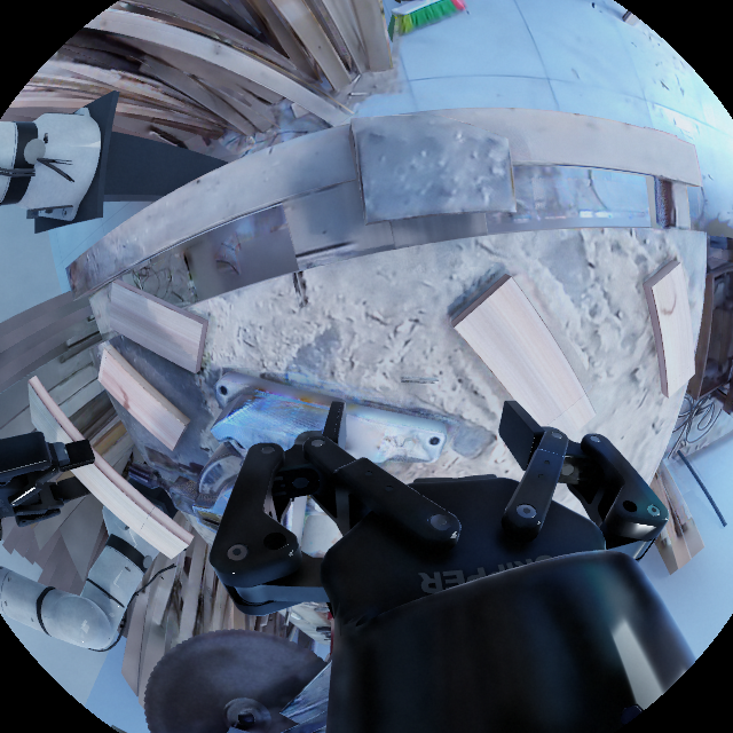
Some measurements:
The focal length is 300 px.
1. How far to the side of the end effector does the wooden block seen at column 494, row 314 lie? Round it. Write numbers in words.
Three inches to the right
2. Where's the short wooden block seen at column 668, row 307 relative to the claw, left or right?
Right
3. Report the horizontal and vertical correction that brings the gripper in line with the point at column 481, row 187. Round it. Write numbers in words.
Two inches to the right, six inches up
